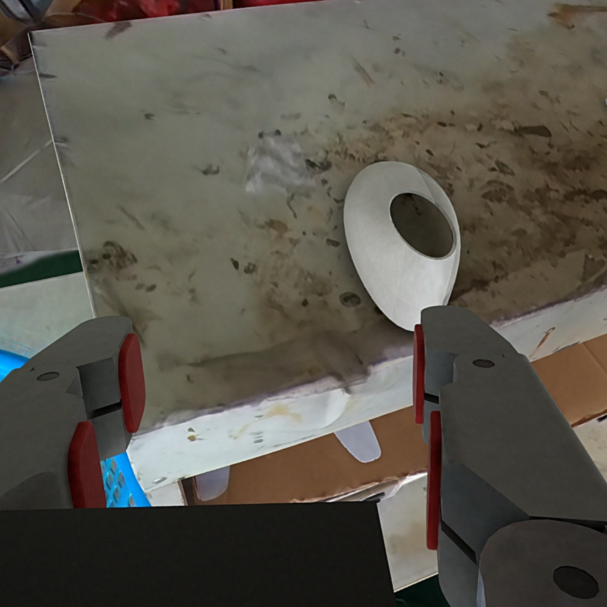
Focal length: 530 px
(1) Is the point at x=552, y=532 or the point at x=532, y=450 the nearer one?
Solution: point at x=552, y=532
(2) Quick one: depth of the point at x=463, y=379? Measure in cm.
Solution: 14.0
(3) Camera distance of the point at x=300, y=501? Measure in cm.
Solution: 53.3
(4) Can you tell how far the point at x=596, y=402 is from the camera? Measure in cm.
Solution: 64.0
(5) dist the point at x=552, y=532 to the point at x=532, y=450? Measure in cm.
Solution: 2.4
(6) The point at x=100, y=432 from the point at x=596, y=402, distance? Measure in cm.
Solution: 63.4
